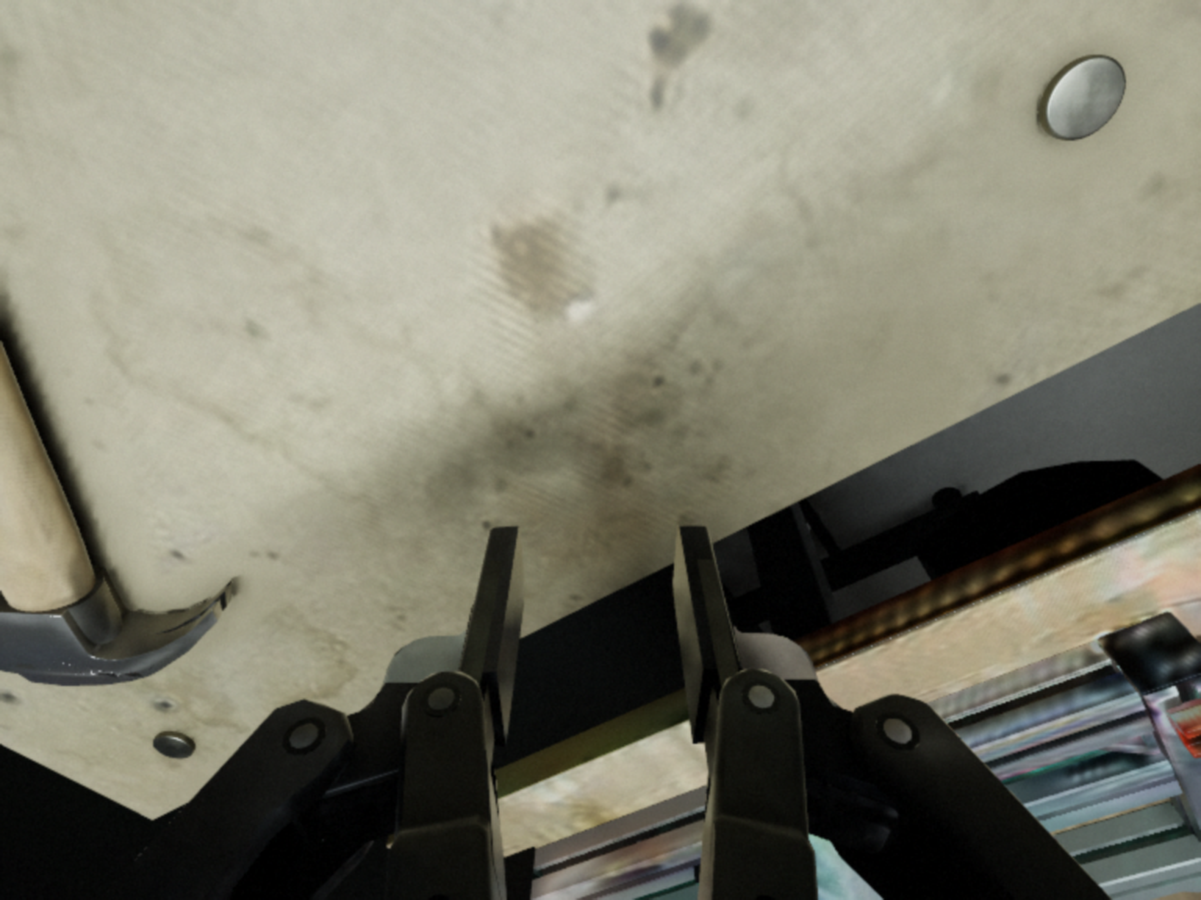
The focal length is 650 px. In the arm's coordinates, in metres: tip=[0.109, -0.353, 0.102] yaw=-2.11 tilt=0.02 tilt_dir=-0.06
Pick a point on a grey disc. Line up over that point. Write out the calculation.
Grey disc: pixel (1070, 92)
Going straight down, the gripper lands at: (602, 443)
Offset right in the image: about 0.094 m
Offset up in the image: about 0.086 m
Image right, in the arm's axes = (cos(yaw), sin(yaw)) = (cos(-2.11), sin(-2.11)) = (-0.513, -0.858)
Image up, in the arm's axes = (-sin(yaw), cos(yaw)) = (0.858, -0.513)
Move = offset right * image right + offset up * image up = 0.094 * (-0.513, -0.858) + 0.086 * (0.858, -0.513) = (0.026, -0.125) m
Target = tip + move = (0.109, -0.353) + (0.026, -0.125) = (0.135, -0.478) m
Distance to move = sqrt(0.026^2 + (-0.125)^2) = 0.128 m
Lined up already (within 0.02 m)? 0.128 >= 0.02, so no
